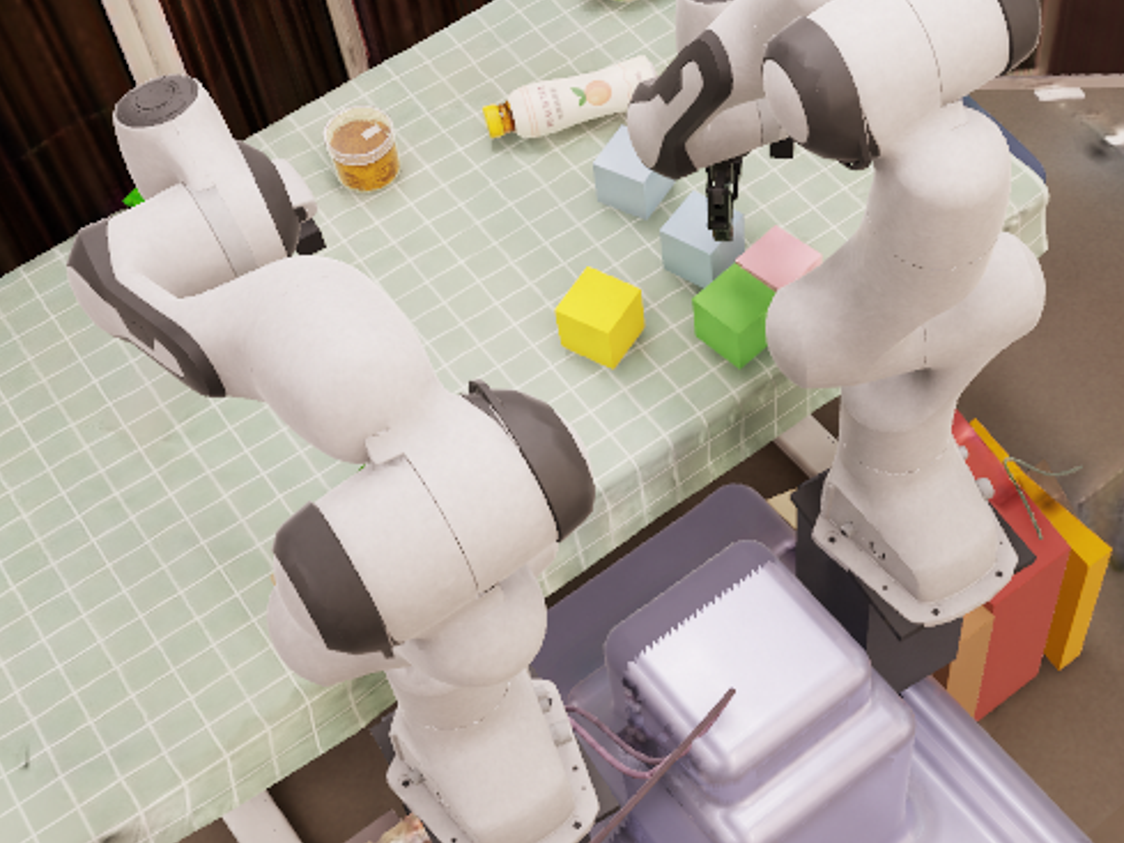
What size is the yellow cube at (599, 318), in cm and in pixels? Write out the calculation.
Real size ≈ 9.8 cm
Edge pixels: (581, 355), (618, 280)
Size in the image = √((618 − 581)² + (355 − 280)²) = 84 px
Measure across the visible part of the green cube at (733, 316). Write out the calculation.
Real size ≈ 9.7 cm
Edge pixels: (710, 348), (760, 281)
Size in the image = √((760 − 710)² + (348 − 281)²) = 84 px
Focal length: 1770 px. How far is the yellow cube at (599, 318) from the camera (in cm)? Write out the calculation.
Depth = focal length × real size / size in the image = 1770 × 9.8 / 84 = 206.5 cm
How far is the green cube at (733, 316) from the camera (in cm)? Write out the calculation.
Depth = focal length × real size / size in the image = 1770 × 9.7 / 84 = 204.4 cm
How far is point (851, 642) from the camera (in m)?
1.771
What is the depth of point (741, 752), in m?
1.708
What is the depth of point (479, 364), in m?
2.019
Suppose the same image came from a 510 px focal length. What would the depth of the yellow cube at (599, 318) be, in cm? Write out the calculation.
Depth = focal length × real size / size in the image = 510 × 9.8 / 84 = 59.5 cm
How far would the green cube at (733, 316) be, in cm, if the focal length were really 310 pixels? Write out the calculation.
Depth = focal length × real size / size in the image = 310 × 9.7 / 84 = 35.8 cm
